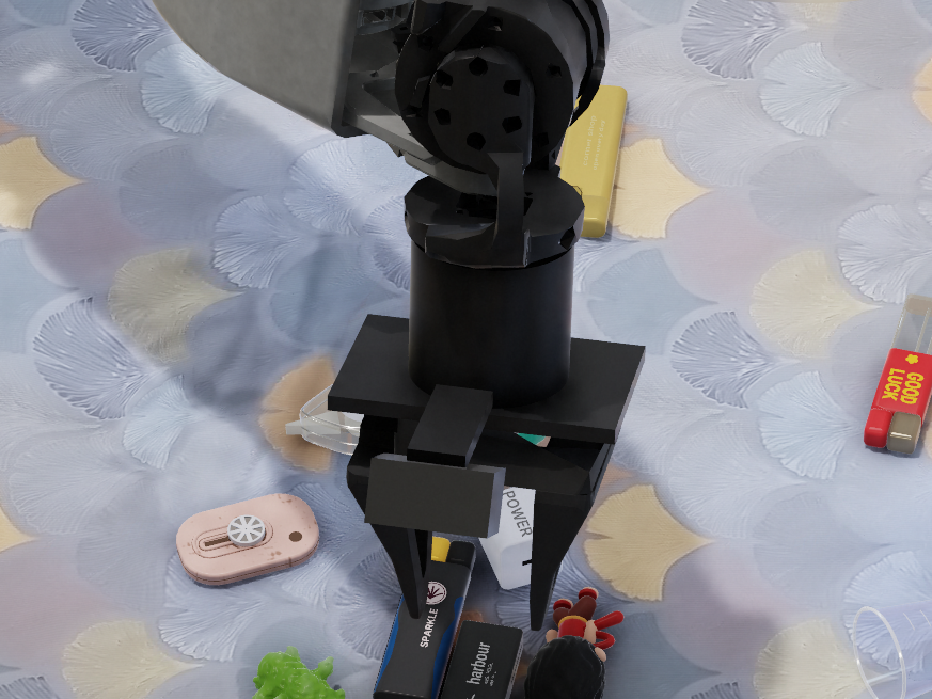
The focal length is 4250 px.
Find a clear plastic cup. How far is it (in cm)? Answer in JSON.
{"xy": [918, 642], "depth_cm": 158.1}
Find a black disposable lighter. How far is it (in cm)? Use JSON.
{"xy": [469, 677], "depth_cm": 160.3}
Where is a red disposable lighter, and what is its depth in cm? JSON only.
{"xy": [916, 330], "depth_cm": 171.3}
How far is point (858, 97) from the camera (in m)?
1.814
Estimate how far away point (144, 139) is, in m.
1.811
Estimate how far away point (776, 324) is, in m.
1.731
